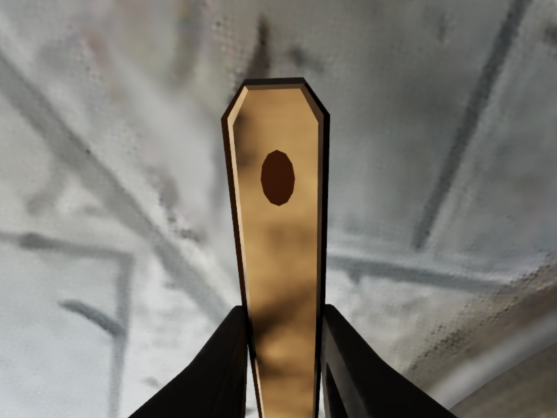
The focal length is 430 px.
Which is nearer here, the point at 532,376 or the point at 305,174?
the point at 305,174

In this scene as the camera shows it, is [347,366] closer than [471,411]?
Yes

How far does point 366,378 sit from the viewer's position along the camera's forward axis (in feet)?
0.240

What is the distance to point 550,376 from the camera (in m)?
0.150

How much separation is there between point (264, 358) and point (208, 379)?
37 millimetres

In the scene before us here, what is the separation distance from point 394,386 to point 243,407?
1.83 inches

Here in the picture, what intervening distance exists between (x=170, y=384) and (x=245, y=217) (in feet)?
0.112

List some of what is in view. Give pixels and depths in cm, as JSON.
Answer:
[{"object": "knife", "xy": [286, 148], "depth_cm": 8.2}]

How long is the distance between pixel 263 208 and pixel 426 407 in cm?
4.6

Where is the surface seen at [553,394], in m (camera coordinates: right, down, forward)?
(0.093, 0.063, 0.144)

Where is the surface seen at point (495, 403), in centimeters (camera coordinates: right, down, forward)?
(8.1, 7.2, 15.8)

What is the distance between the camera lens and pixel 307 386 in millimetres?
114

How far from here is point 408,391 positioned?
69mm

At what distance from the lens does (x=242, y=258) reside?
10.0cm

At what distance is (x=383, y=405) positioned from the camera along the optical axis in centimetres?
6.5

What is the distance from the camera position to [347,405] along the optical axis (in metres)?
0.078

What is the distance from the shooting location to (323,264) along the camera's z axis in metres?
0.101

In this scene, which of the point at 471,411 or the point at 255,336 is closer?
the point at 255,336
